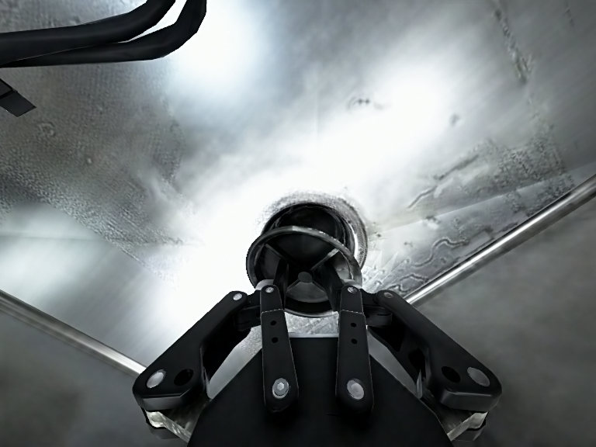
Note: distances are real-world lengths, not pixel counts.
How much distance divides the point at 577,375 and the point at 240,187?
23.6cm

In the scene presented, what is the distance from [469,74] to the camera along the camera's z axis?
130 mm

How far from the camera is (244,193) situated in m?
0.161

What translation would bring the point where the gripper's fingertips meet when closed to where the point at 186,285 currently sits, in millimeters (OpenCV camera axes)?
(-119, 23, 26)

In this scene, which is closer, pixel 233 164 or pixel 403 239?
pixel 233 164

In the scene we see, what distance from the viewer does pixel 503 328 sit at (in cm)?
13.4

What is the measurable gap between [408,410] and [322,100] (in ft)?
0.559

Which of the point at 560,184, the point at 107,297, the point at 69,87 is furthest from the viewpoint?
the point at 107,297

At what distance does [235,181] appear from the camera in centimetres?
15.7

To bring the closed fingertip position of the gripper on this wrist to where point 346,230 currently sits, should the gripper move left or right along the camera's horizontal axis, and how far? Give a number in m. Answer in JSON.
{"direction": "right", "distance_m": 0.045}

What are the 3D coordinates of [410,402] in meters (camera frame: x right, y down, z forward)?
(0.039, 0.062, 0.065)

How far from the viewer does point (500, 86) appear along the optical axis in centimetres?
13.2

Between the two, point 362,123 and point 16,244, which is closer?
point 362,123

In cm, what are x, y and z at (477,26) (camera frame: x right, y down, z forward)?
(11.5, -12.6, 12.0)

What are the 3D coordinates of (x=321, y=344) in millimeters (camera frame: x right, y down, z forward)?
(11, 55, 86)

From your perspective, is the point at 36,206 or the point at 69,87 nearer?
the point at 69,87

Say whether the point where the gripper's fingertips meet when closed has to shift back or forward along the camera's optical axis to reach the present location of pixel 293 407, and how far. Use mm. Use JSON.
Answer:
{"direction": "back", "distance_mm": 103}

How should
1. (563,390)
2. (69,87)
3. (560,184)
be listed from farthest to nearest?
1. (560,184)
2. (69,87)
3. (563,390)

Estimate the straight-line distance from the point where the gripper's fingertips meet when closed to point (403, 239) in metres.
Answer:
0.097

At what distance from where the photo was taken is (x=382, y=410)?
0.206ft

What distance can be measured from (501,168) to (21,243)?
1.375ft

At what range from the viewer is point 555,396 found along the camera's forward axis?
101 mm

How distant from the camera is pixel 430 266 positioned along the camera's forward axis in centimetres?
18.1

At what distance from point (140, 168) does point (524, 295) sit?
309 millimetres

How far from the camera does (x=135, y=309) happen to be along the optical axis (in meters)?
0.197

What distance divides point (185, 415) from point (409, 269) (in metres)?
0.191

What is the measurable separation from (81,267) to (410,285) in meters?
0.320
